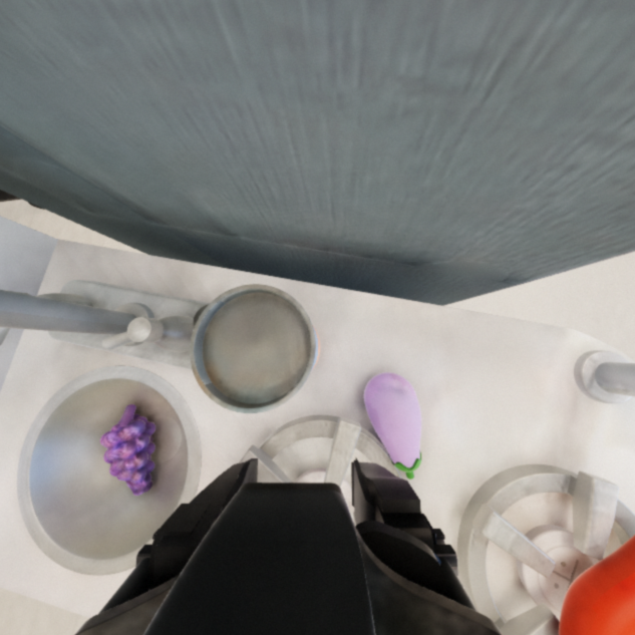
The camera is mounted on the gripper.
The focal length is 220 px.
Prompt: Could you check which is nearer to the camera, the purple grapes at pixel (131,462) or the spout at pixel (35,313)?
Response: spout

Prompt: The tin can at pixel (281,345) — depth, in centimetres? Leave out the unit.
Response: 11.8

Prompt: I'd like to know which is nearer the camera: the spot at pixel (456,242) or the spot at pixel (260,171).
Response: spot at pixel (260,171)

Prompt: Can you tell how much farther the camera is from the spot at pixel (369,239) than from the spot at pixel (225,572), in centimetres? Leave out the unit.
Response: 17.8

Prompt: Estimate the distance between the camera and the spot at pixel (474,174). In centimetres, please. Leave out the unit.
Response: 11.5

Prompt: Length of the straight line joining the spout at pixel (35,313) and the purple grapes at pixel (131,462), in centimetres? Leave out the unit.
Response: 16.7

